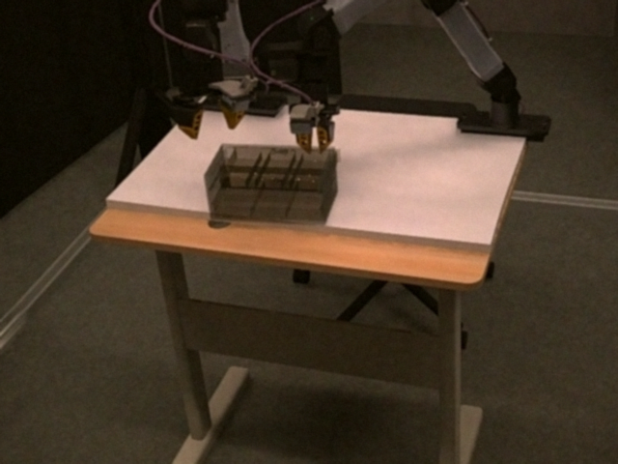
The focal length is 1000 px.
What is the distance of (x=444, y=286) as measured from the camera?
1.782 metres

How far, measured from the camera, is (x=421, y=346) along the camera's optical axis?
2047 mm

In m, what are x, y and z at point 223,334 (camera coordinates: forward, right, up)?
(2.216, -0.190, -0.228)

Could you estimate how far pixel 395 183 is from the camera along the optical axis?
2040mm

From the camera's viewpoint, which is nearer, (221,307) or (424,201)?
(424,201)

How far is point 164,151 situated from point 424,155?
0.579 meters

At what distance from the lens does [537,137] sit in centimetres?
214.7

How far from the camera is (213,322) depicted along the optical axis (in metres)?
2.205

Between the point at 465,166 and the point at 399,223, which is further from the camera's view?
the point at 465,166

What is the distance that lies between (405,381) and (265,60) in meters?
0.731

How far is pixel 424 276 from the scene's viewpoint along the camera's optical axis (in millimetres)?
1788

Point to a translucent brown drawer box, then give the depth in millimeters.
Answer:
(233, 188), 1920 millimeters

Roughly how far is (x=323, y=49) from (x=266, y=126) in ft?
1.361

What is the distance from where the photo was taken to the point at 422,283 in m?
1.795

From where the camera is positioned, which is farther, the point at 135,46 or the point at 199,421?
the point at 135,46

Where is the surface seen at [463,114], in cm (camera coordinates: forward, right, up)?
(223.2, 34.7, 26.3)

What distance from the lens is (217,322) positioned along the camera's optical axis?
7.220ft

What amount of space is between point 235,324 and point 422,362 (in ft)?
1.378
